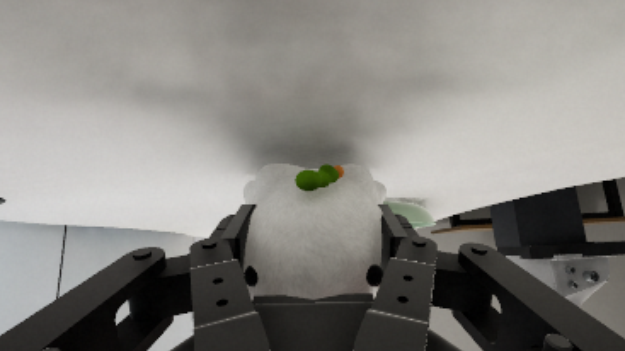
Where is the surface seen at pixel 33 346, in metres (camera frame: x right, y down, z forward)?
(-0.055, 0.034, 0.072)

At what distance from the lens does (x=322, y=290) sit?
0.107 metres

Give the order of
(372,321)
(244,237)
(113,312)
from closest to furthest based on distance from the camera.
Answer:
1. (372,321)
2. (113,312)
3. (244,237)

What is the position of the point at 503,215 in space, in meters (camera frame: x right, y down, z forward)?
(0.463, 0.099, 0.776)

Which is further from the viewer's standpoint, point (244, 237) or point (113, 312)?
point (244, 237)

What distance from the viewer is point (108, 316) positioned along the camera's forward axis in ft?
0.284

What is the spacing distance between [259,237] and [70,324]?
0.176 ft

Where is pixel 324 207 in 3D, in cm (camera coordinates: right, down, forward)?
(0.5, 1.1, 11.6)

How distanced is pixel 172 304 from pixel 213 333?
0.052 meters

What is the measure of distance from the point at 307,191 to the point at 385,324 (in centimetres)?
6.8

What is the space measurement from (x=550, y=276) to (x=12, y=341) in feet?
2.792

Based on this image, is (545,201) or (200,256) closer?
(200,256)

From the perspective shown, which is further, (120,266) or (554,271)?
(554,271)

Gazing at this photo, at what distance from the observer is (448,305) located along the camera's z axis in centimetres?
10.6

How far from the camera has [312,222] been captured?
111mm

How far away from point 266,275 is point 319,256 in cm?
2.0

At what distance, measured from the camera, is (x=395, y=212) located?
33.8 cm

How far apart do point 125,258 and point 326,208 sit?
0.207ft

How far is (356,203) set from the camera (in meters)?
0.127

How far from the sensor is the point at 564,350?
6.5 centimetres

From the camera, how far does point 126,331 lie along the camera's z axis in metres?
0.103

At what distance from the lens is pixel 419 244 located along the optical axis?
107mm

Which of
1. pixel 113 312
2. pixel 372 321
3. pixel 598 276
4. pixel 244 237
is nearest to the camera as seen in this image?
pixel 372 321
